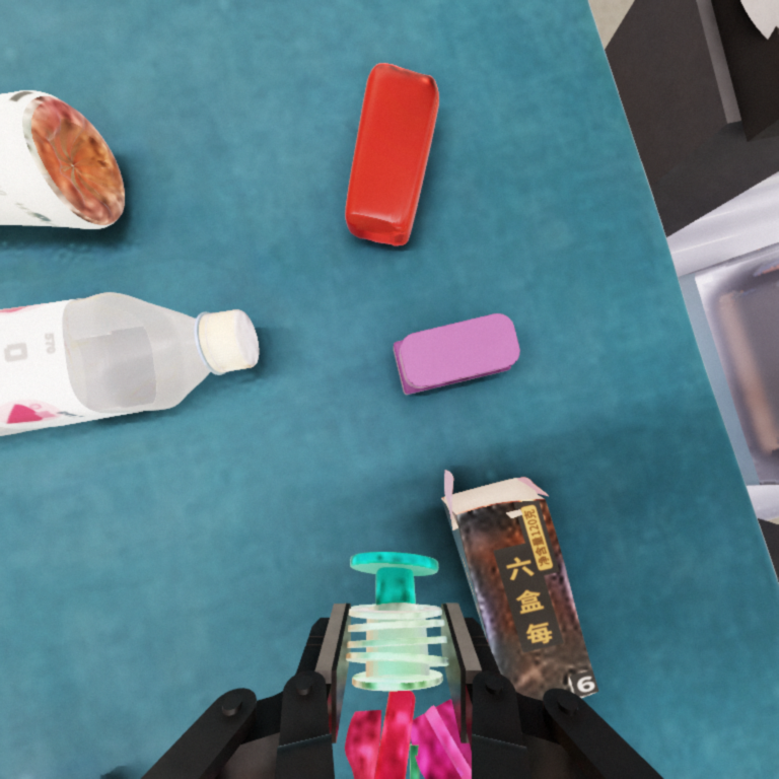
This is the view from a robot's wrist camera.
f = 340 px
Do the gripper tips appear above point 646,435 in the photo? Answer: Nope
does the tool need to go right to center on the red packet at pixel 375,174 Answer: Nope
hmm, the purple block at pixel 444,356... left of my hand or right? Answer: right
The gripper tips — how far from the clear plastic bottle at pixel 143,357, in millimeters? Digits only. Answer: 169
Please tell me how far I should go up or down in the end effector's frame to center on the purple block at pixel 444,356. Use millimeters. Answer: 117 up
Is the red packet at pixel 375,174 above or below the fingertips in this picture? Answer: Above
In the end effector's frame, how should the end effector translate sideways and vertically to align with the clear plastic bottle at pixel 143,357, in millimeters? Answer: 122 left, 114 up
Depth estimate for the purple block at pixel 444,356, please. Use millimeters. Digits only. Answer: 179
